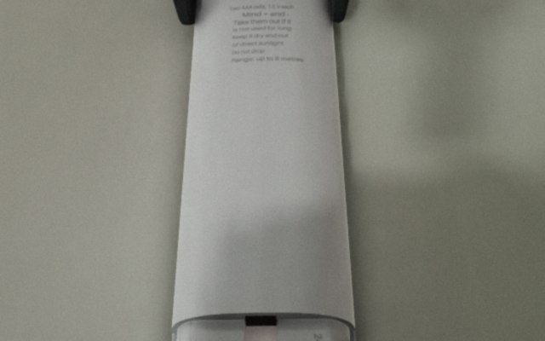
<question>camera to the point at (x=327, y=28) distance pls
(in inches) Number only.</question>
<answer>6.7</answer>
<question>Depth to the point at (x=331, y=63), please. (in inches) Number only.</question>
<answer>6.5</answer>
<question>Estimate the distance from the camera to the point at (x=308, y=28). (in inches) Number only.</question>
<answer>6.5</answer>
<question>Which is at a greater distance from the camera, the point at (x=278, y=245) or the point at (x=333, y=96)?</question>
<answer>point at (x=333, y=96)</answer>
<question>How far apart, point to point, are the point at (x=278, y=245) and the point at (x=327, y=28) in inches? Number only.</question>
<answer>3.1</answer>
